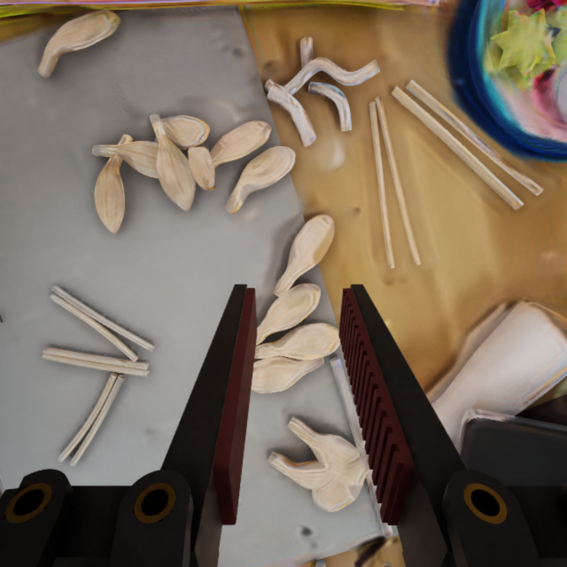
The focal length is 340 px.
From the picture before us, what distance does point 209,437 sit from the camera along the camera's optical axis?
2.70 inches

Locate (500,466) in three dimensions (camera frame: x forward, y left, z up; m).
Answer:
(0.221, -0.140, -0.119)

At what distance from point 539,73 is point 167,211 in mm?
288

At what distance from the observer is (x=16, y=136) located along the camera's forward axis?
0.26 m

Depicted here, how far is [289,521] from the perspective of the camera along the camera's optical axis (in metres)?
0.27

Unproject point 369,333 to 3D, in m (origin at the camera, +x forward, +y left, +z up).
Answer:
(0.099, -0.025, -0.015)

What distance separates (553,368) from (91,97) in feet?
1.26

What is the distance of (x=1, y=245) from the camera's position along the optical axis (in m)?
0.26

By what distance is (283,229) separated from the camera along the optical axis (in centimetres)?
26.2

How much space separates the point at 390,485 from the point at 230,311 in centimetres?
6.4

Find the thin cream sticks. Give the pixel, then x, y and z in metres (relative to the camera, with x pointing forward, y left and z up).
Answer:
(384,208), at (0.262, -0.078, 0.057)

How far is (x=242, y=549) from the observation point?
10.72 inches

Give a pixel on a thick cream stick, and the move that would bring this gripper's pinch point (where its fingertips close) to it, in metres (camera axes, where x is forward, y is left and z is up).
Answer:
(424, 116), offset (0.128, -0.101, 0.137)

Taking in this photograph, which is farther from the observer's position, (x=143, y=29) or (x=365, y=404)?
(x=143, y=29)

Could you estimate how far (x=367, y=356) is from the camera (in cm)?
9.2

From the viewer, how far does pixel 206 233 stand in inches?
10.27

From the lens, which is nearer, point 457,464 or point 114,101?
point 457,464

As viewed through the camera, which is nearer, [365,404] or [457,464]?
[457,464]

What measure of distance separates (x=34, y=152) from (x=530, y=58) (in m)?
0.36
